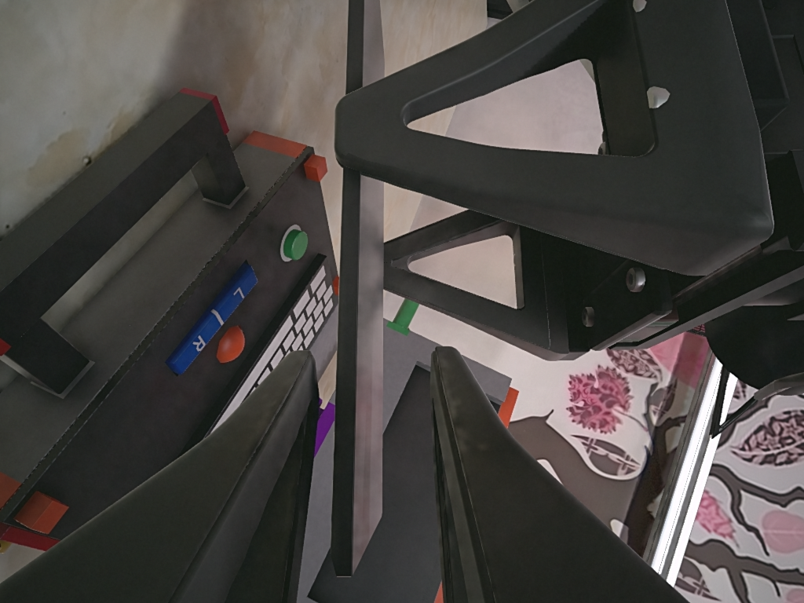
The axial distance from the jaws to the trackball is eleven centimetres.
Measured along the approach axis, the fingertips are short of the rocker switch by nine centimetres.
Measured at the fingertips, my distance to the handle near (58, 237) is thirteen centimetres.
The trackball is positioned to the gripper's left.
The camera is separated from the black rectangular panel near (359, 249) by ten centimetres.
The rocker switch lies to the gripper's left.
